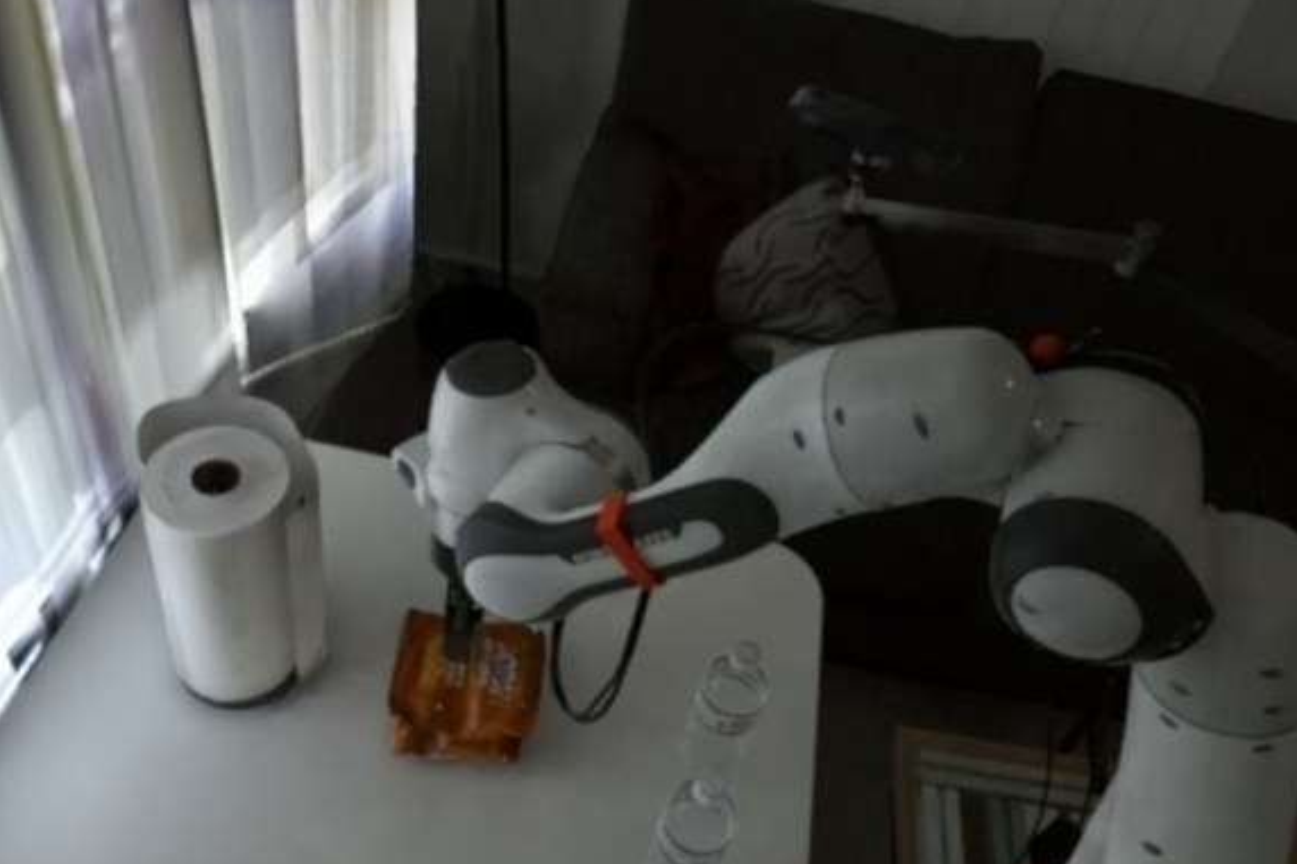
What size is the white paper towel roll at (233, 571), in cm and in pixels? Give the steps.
Real span ≈ 30.8 cm
Opposite edges: (224, 395), (240, 700)
Span in the image = sqrt((240 - 224)^2 + (700 - 395)^2) = 305 px
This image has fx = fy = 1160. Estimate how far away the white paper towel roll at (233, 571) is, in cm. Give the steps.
Depth = focal length * real span / span in the image = 1160 * 30.8 / 305 = 117.1 cm
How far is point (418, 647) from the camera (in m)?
1.164
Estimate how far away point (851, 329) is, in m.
2.175
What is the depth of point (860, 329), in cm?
218.6
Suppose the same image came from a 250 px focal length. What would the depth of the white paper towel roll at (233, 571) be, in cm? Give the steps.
Depth = focal length * real span / span in the image = 250 * 30.8 / 305 = 25.2 cm
